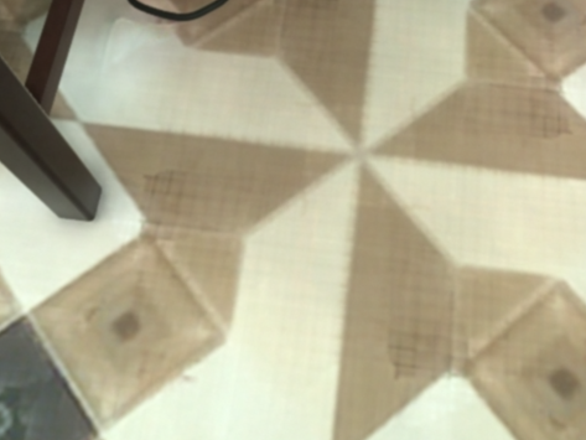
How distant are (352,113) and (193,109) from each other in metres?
0.17

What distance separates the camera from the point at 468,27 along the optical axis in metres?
0.79

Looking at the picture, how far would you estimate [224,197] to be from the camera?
739mm

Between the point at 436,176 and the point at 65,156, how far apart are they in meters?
0.36

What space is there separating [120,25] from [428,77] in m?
0.35

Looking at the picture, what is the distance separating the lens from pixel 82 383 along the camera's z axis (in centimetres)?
68.9

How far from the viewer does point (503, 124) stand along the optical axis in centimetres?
75.6

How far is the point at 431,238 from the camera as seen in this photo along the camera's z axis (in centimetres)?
72.2

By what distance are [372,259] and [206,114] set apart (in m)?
0.23

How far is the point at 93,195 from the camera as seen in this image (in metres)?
0.71

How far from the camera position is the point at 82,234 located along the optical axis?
73.0cm

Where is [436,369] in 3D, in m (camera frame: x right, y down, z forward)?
(0.132, 0.134, 0.686)

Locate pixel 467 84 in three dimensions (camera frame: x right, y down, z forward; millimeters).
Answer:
(190, -148, 770)

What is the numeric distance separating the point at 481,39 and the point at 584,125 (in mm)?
145

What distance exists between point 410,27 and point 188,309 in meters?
0.39

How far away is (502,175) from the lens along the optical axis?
0.74 metres

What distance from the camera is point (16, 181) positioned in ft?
2.46

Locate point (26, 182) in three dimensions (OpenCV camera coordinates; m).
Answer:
(-0.231, -0.034, 0.630)
